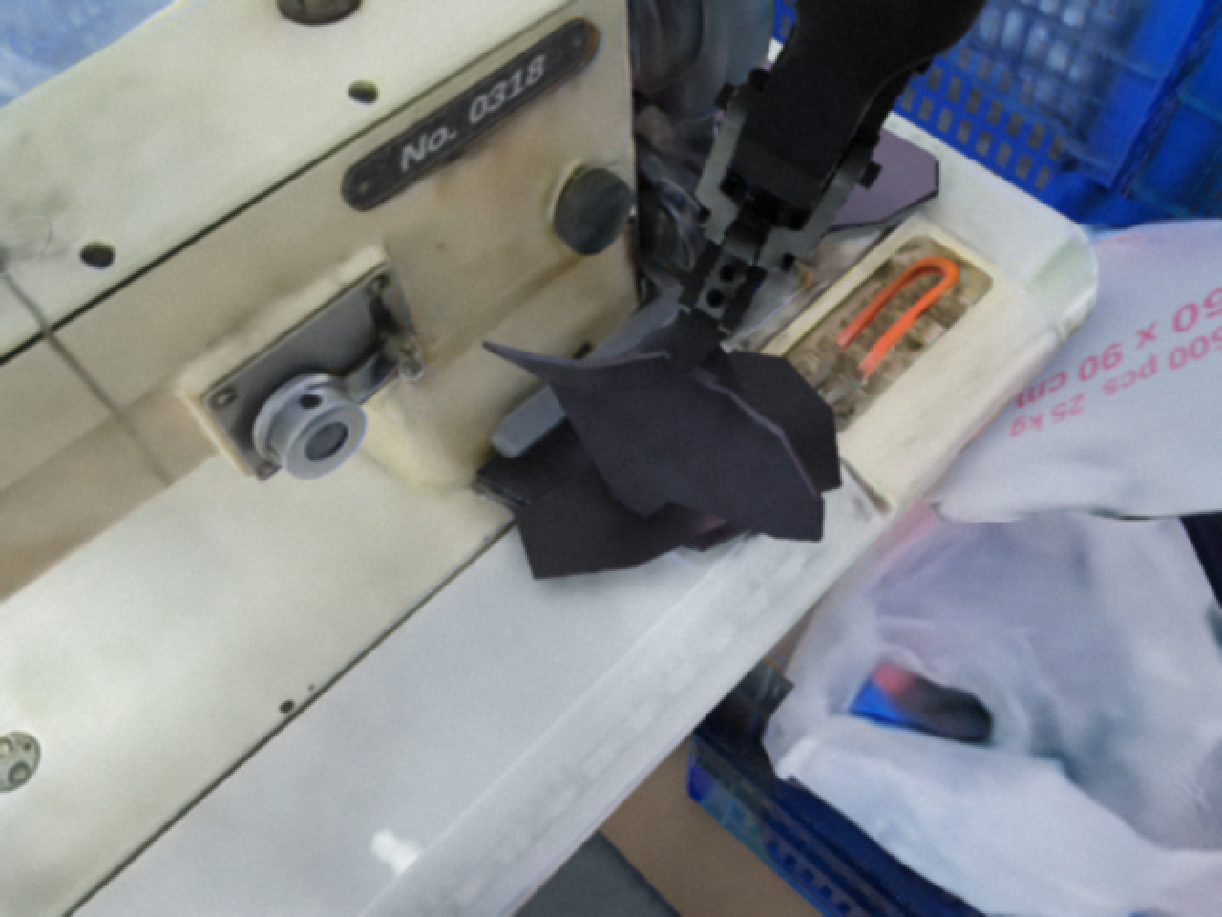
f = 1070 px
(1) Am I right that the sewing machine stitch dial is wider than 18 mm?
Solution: yes
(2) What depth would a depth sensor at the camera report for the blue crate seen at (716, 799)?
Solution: 1130 mm
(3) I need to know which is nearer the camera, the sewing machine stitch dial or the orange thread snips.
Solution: the sewing machine stitch dial
